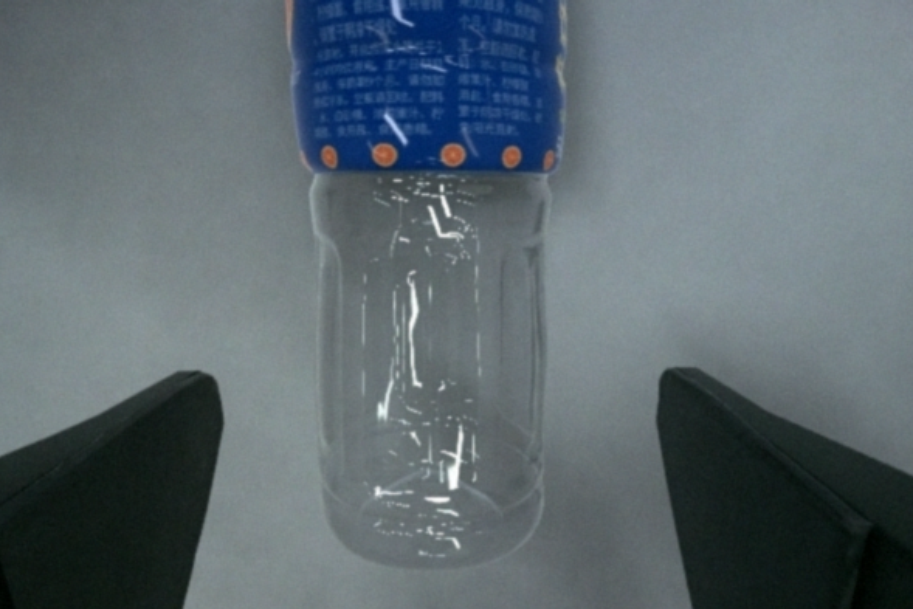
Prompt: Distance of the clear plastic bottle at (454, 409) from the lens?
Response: 14.5 centimeters

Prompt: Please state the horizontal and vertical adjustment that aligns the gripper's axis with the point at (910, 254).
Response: Right by 14.4 centimeters and up by 2.4 centimeters

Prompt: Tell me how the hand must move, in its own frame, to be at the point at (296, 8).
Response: Left by 3.0 centimeters, up by 8.2 centimeters and forward by 3.0 centimeters

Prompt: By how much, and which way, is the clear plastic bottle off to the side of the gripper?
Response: Right by 0.2 centimeters

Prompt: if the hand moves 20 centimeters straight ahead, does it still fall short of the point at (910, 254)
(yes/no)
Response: No

